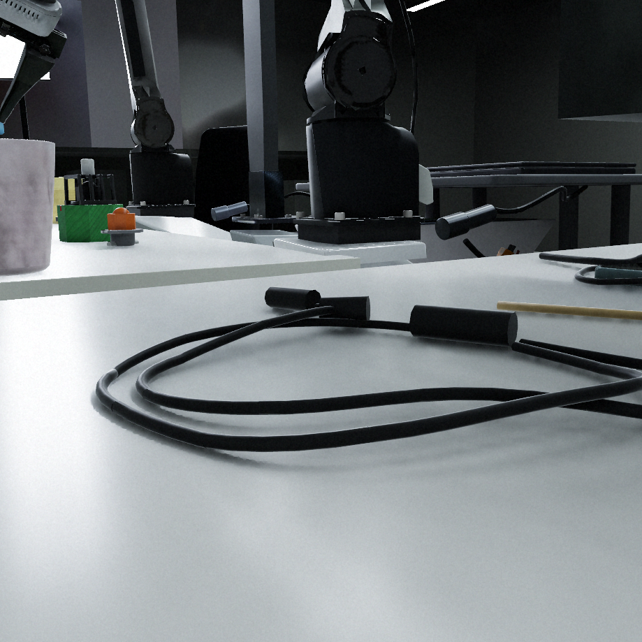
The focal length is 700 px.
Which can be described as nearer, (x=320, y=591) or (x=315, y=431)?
(x=320, y=591)

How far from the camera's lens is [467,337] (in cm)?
23.9

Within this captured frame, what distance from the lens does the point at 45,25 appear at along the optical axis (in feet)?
1.702

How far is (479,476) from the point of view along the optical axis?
13.0cm

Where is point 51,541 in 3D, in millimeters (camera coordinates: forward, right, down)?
(107, -41, 34)

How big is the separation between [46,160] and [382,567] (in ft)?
1.352

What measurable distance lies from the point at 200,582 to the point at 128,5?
1120mm

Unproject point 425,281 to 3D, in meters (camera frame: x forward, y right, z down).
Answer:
(0.414, 0.062, -0.024)

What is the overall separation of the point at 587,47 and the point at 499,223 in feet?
1.898

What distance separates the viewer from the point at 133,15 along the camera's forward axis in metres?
1.057

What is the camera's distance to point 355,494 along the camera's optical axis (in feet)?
0.401

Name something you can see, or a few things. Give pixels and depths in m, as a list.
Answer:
- orange faceted knob (125, 222): 0.685 m
- black slatted bracket (88, 166): 0.772 m

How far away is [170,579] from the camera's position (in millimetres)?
96

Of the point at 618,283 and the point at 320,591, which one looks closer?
the point at 320,591

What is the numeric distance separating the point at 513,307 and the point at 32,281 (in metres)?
0.287

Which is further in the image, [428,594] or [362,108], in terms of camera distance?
[362,108]

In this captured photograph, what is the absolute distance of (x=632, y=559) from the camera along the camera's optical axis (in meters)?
0.100

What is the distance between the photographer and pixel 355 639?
0.271 ft
